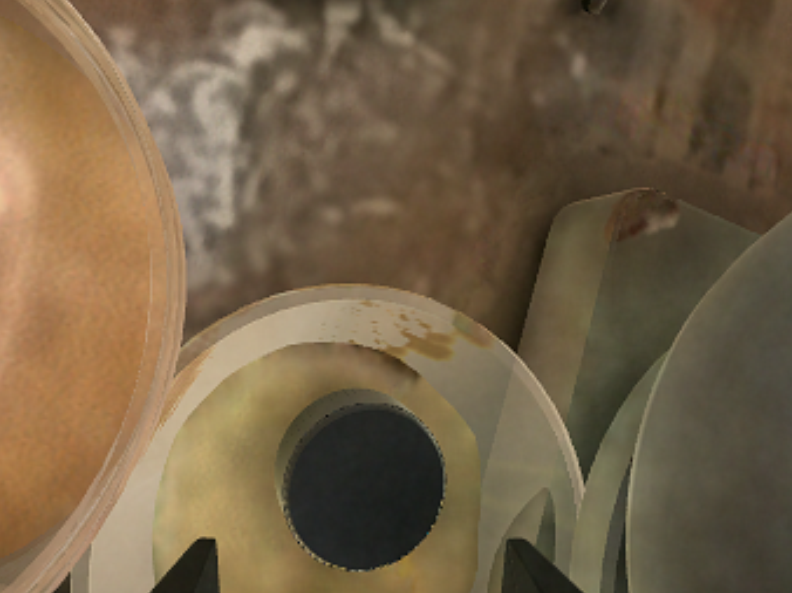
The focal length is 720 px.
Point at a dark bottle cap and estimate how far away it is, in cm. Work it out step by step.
Pixel: (345, 519)
Opposite edges: (295, 417), (421, 543)
Size in the image = sqrt((421 - 295)^2 + (543 - 417)^2) = 178 px
Real size ≈ 4.0 cm
Distance = focal length * real size / size in the image = 720 * 4.0 / 178 = 16.2 cm
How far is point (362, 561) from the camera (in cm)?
16.0
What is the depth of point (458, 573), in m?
0.180
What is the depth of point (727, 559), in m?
0.095
